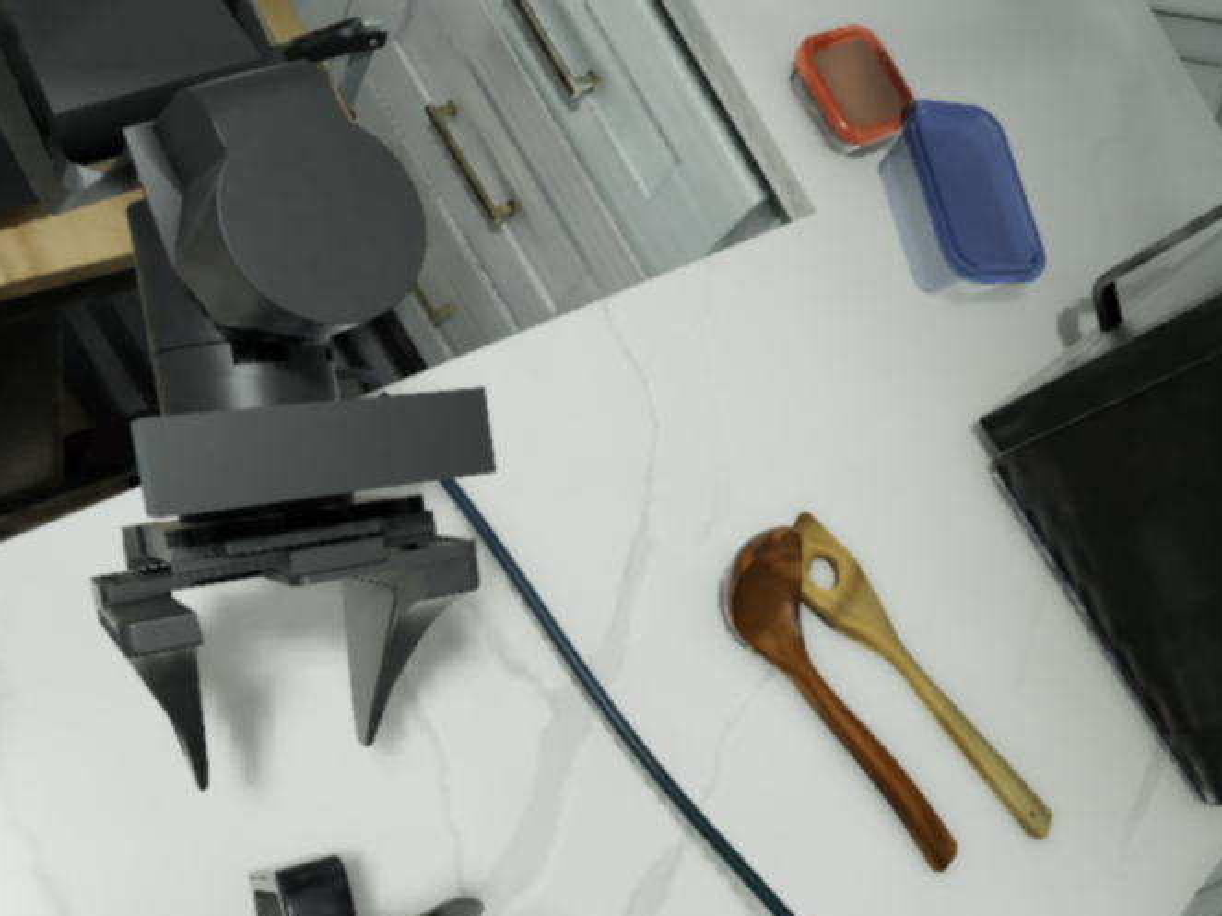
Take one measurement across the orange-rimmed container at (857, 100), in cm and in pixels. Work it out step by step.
True size: about 10.1 cm
Edges: (817, 33), (881, 140)
Apparent size = sqrt((881 - 817)^2 + (140 - 33)^2) = 125 px
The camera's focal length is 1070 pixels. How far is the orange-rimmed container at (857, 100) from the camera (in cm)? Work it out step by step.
Distance = focal length * true size / apparent size = 1070 * 10.1 / 125 = 86.5 cm
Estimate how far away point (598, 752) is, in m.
0.655
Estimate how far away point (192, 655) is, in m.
0.336
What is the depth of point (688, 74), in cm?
92.9
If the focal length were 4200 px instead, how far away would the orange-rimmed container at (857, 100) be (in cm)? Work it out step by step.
Distance = focal length * true size / apparent size = 4200 * 10.1 / 125 = 339.4 cm
